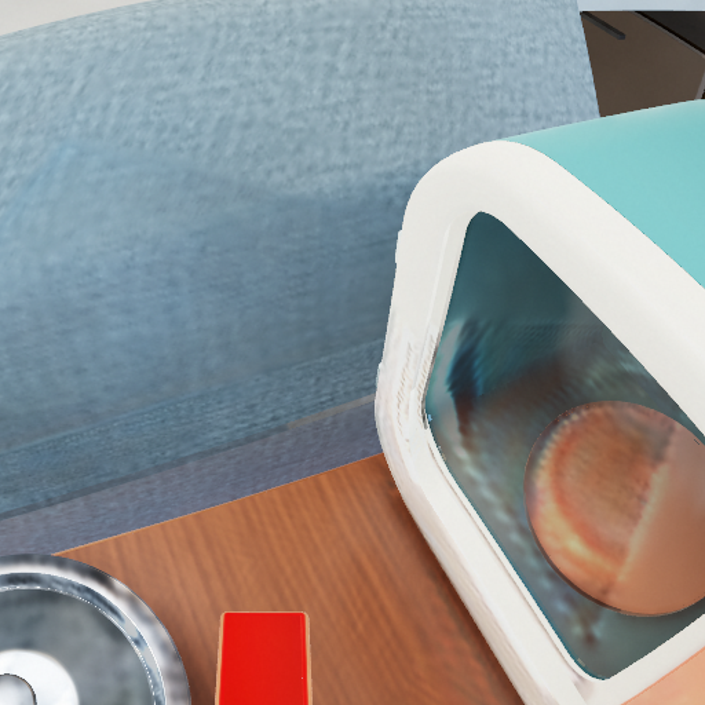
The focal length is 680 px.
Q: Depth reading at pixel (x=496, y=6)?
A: 31.4 centimeters
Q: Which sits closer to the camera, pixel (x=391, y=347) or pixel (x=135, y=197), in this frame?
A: pixel (x=391, y=347)
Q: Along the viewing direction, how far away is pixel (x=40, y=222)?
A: 23.1 centimeters
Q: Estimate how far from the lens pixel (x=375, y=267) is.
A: 30.8 centimeters
